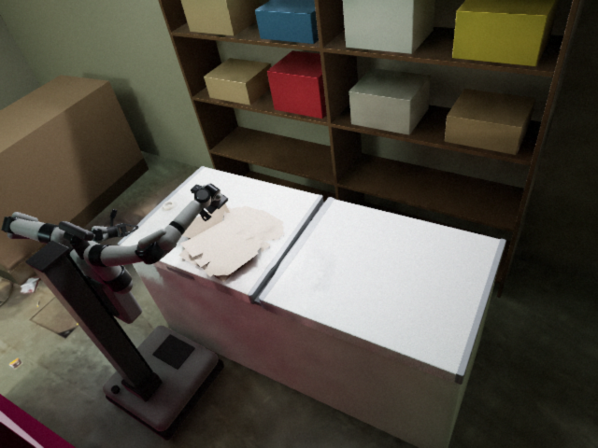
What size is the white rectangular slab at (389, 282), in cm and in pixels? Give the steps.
Real size ≈ 85.8 cm
Edges: (288, 251), (484, 313)
Size in pixels = sqrt((484 - 288)^2 + (313 - 251)^2) = 206 px
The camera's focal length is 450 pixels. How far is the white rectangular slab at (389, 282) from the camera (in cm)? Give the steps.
Depth = focal length * real size / size in pixels = 450 * 85.8 / 206 = 187.4 cm
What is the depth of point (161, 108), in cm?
392.8
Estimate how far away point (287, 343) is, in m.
2.086
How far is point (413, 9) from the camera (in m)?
1.929
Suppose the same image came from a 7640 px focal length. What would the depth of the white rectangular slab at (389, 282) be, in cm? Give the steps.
Depth = focal length * real size / size in pixels = 7640 * 85.8 / 206 = 3182.1 cm
